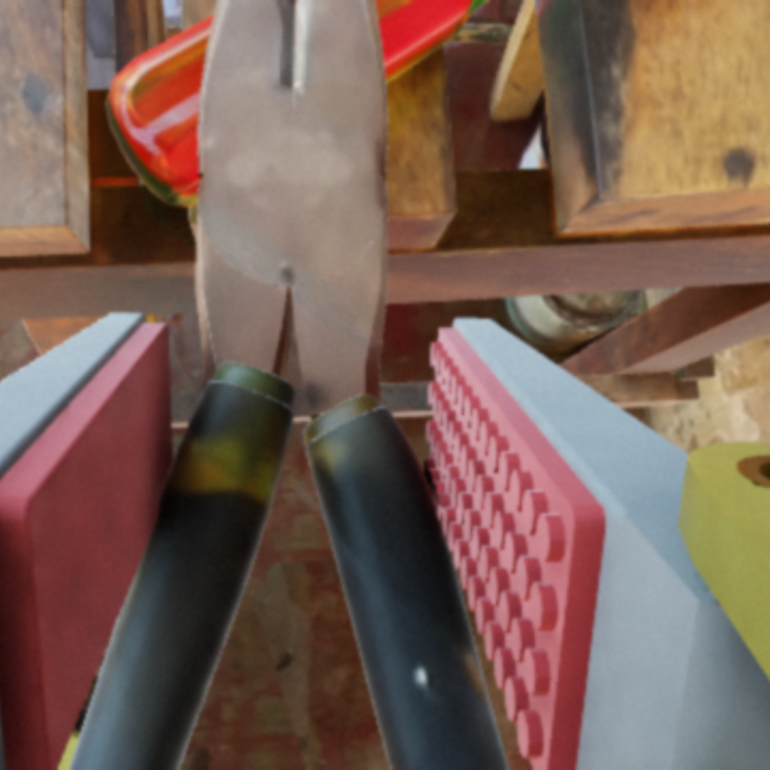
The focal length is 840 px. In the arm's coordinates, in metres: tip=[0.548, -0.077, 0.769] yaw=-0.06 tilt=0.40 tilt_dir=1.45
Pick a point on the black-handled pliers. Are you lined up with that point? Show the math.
Black-handled pliers: at (285, 152)
Going straight down, the gripper lands at: (284, 476)
Gap right in the image ≈ -0.002 m
Gap up in the image ≈ 0.033 m
Image right, in the arm's axes = (cos(yaw), sin(yaw)) = (cos(-0.06), sin(-0.06)) = (0.998, -0.060)
Image up, in the arm's axes = (-sin(yaw), cos(yaw)) = (0.060, 0.998)
Move = gap right * image right + gap up * image up = -0.002 * (0.998, -0.060) + 0.033 * (0.060, 0.998) = (0.000, 0.033) m
New position = tip + move = (0.548, -0.077) + (0.000, 0.033) = (0.548, -0.044) m
Length of the move = sqrt(0.000^2 + 0.033^2) = 0.033 m
Lined up (within 0.02 m)? 0.033 >= 0.02, so no
